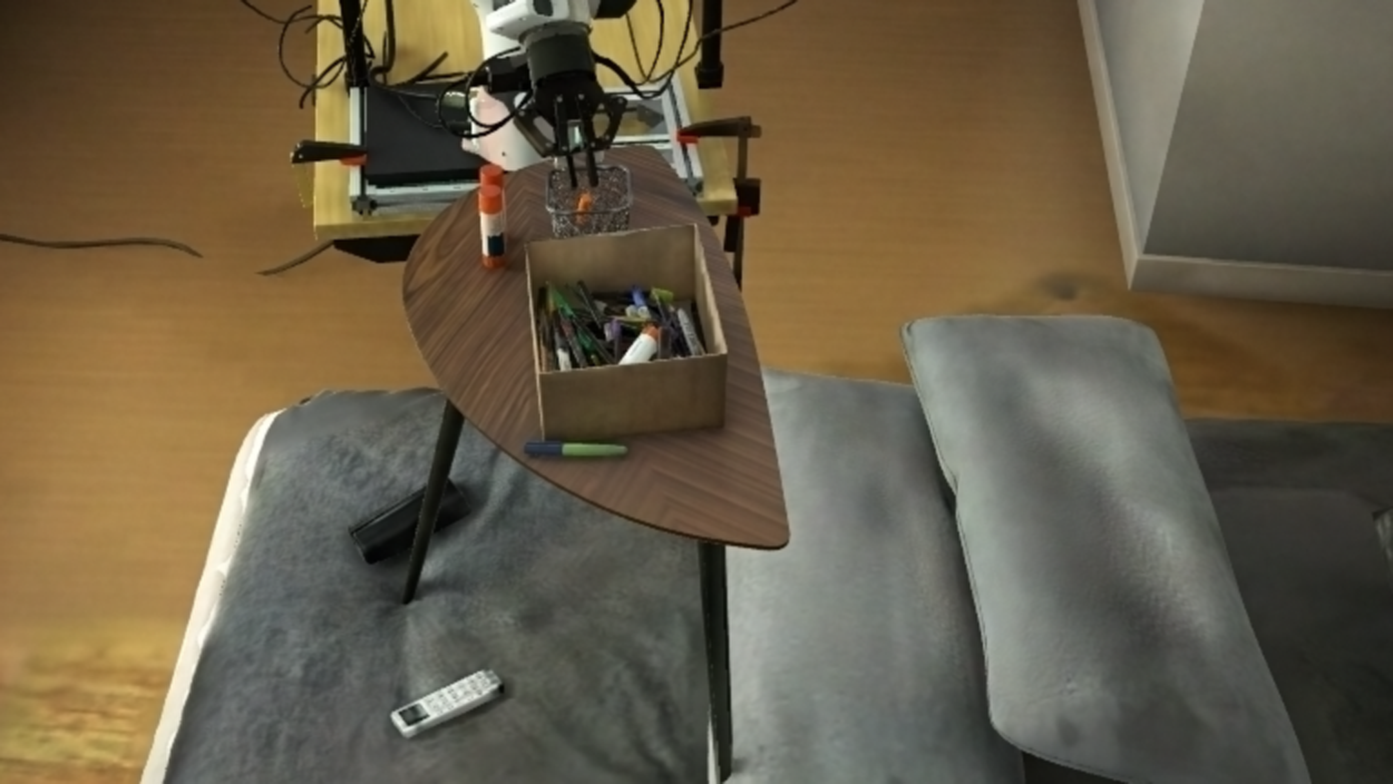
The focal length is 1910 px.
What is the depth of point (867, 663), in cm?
224.1
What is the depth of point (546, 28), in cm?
218.2
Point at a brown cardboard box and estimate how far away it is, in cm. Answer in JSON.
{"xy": [561, 392], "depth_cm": 200.3}
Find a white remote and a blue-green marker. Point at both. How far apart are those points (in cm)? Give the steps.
White remote: at (463, 695), depth: about 239.2 cm
Blue-green marker: at (563, 450), depth: about 203.2 cm
Difference in the image plane: about 35.2 cm
Depth difference = 239.2 - 203.2 = 36.0 cm
Distance = sqrt(difference in the image plane^2 + depth difference^2) = sqrt(35.2^2 + 36.0^2) = 50.3 cm
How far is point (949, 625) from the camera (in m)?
2.291
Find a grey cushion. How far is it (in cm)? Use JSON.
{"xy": [1054, 494], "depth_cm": 232.3}
